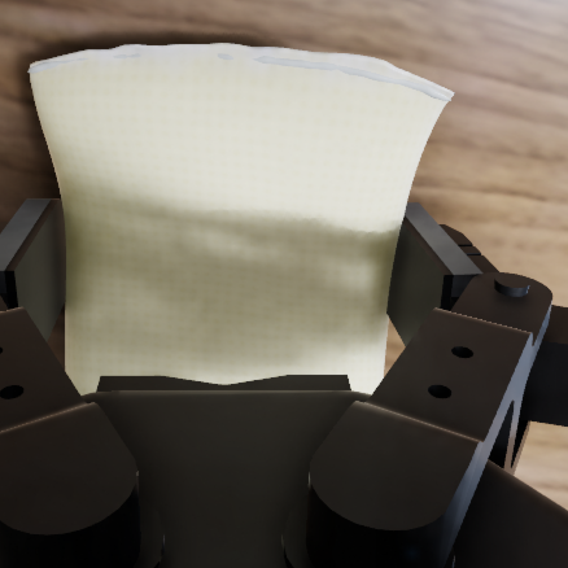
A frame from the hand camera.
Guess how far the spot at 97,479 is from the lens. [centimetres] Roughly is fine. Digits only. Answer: 6
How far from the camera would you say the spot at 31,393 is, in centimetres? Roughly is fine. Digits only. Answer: 8
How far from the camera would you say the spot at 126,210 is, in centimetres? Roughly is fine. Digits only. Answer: 14
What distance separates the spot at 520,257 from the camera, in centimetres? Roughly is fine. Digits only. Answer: 17
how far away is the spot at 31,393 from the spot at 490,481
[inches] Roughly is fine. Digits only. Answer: 2
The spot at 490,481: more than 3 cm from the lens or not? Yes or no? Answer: Yes
